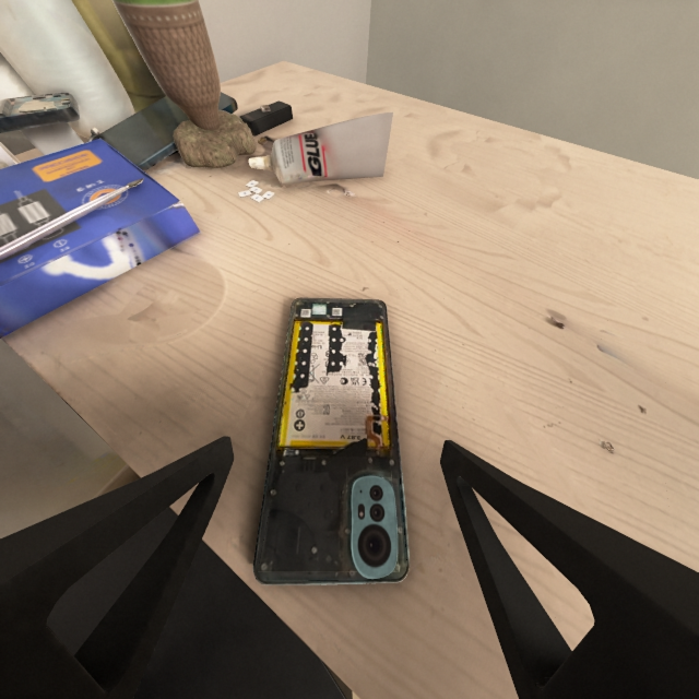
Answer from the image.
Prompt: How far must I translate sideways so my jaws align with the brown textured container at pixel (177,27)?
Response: 13.6 centimetres left

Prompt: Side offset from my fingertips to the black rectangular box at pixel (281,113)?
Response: 8.6 centimetres left

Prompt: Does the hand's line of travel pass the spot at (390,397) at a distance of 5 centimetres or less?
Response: Yes

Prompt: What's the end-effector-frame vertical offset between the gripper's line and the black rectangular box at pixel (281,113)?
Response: 28.5 centimetres up

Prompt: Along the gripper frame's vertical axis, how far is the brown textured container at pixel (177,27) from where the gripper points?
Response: 26.9 centimetres up

